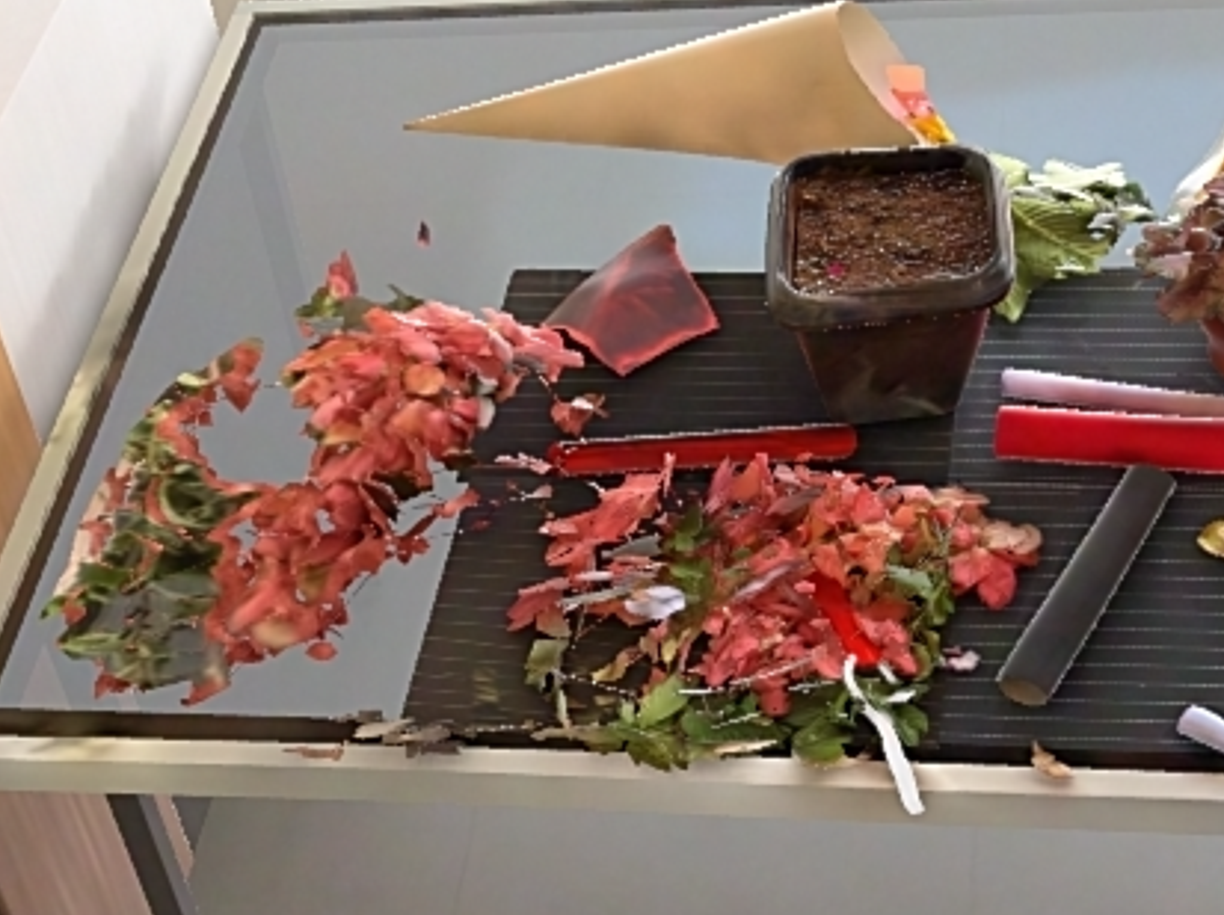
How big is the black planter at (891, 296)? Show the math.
Actual size: about 24.4 cm
Opposite edges: (882, 148), (899, 417)
Size in pixels = sqrt((899 - 882)^2 + (417 - 148)^2) = 270 px
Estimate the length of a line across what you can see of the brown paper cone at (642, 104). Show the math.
Actual size: about 52.9 cm
Opposite edges: (427, 132), (921, 68)
Size in pixels = sqrt((921 - 427)^2 + (132 - 68)^2) = 498 px
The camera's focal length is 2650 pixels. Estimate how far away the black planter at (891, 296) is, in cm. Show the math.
Depth = focal length * actual size / size in pixels = 2650 * 24.4 / 270 = 239.5 cm
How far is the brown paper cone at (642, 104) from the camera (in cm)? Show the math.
Depth = focal length * actual size / size in pixels = 2650 * 52.9 / 498 = 281.5 cm
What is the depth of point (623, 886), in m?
3.140
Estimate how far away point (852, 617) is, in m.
2.190
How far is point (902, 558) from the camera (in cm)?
225.8
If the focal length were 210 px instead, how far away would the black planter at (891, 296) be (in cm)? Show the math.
Depth = focal length * actual size / size in pixels = 210 * 24.4 / 270 = 19.0 cm
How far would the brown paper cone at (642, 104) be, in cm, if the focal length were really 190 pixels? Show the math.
Depth = focal length * actual size / size in pixels = 190 * 52.9 / 498 = 20.2 cm
